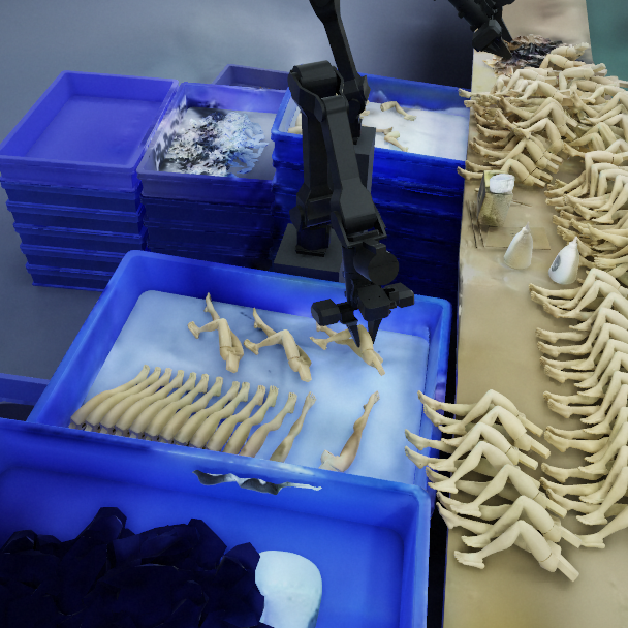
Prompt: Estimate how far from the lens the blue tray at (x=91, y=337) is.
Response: 1.23 meters.

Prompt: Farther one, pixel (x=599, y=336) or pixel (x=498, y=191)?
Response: Pixel (x=498, y=191).

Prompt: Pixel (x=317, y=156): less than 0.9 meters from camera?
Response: No.

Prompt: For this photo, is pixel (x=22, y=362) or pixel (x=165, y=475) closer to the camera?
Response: Pixel (x=165, y=475).

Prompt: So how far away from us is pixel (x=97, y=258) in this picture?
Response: 2.34 meters.

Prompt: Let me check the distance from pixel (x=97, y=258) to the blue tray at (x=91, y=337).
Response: 1.18 meters.

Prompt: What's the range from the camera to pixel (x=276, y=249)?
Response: 2.21 meters.

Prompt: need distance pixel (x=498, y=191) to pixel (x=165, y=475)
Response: 0.90 meters.

